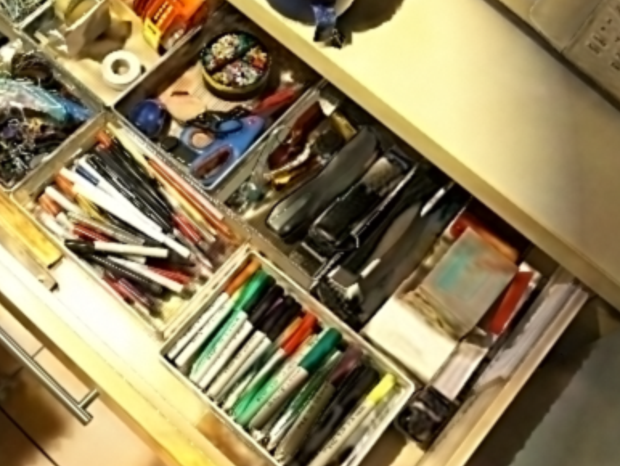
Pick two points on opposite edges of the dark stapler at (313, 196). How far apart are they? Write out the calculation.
Real size ≈ 16.0 cm
Edges: (273, 232), (378, 138)
Size in the image = sqrt((378 - 273)^2 + (232 - 138)^2) = 141 px
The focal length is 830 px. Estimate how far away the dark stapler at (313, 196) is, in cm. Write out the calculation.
Depth = focal length * real size / size in the image = 830 * 16.0 / 141 = 94.2 cm
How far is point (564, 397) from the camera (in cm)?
81.6
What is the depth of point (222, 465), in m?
0.725
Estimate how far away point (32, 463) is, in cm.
152.8
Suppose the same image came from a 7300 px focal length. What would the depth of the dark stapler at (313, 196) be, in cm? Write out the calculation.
Depth = focal length * real size / size in the image = 7300 * 16.0 / 141 = 828.4 cm
